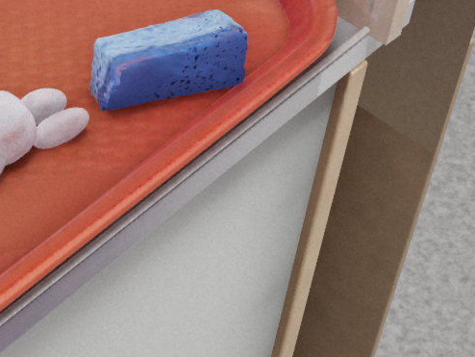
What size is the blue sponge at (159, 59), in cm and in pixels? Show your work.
True size ≈ 7.1 cm
Edge pixels: (91, 73), (246, 43)
Size in the image = √((246 - 91)² + (73 - 43)²) = 158 px
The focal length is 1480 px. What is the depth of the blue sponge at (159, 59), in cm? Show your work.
Distance = focal length × true size / size in the image = 1480 × 7.1 / 158 = 66.5 cm
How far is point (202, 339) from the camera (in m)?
0.78
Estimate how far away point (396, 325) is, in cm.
154.2
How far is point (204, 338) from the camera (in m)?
0.79
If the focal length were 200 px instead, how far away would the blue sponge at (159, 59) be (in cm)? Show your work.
Distance = focal length × true size / size in the image = 200 × 7.1 / 158 = 9.0 cm
